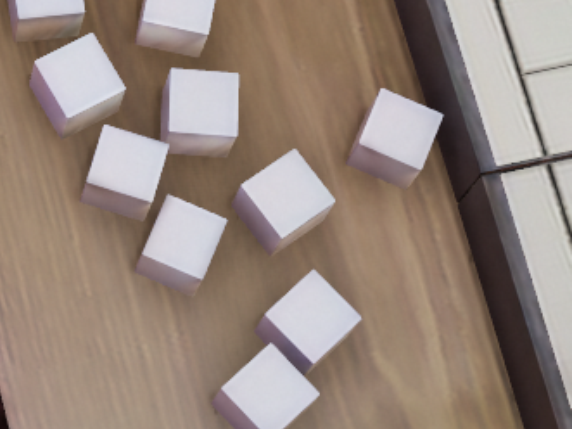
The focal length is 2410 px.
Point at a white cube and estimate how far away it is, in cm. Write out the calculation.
Pixel: (393, 140)
Edge pixels: (378, 177), (411, 100)
Apparent size = √((411 - 378)² + (177 - 100)²) = 84 px
Physical size ≈ 1.4 cm
Depth = focal length × physical size / apparent size = 2410 × 1.4 / 84 = 40.2 cm
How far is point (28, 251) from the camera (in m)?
0.389
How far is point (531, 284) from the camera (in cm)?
37.7
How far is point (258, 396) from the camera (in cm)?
37.3
